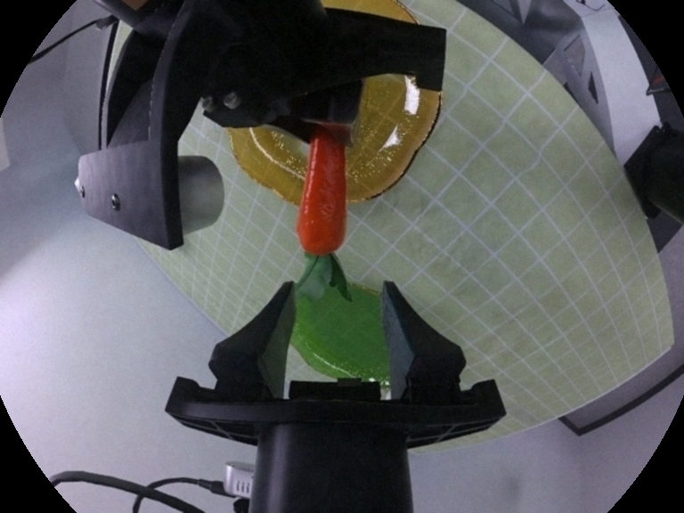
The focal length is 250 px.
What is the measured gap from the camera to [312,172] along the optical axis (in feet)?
0.537

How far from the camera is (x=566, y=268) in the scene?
222mm

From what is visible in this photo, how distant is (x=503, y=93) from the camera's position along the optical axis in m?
0.172

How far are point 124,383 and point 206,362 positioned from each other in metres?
0.233

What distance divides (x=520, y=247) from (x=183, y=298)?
768 millimetres

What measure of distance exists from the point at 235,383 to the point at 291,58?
0.129 m

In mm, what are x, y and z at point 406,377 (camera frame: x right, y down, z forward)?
(27, 50, 96)

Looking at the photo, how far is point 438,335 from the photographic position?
0.102m

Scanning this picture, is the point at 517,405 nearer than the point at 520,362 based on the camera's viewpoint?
No

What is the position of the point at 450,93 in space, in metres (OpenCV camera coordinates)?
(0.102, -0.154, 0.190)

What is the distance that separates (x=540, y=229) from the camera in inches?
8.64

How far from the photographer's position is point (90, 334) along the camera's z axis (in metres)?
0.395

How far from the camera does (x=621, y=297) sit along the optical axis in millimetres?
194

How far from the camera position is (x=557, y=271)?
9.04 inches

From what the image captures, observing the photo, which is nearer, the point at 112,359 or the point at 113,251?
the point at 112,359

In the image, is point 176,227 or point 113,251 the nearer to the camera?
point 176,227

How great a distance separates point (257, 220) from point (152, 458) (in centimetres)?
58.1
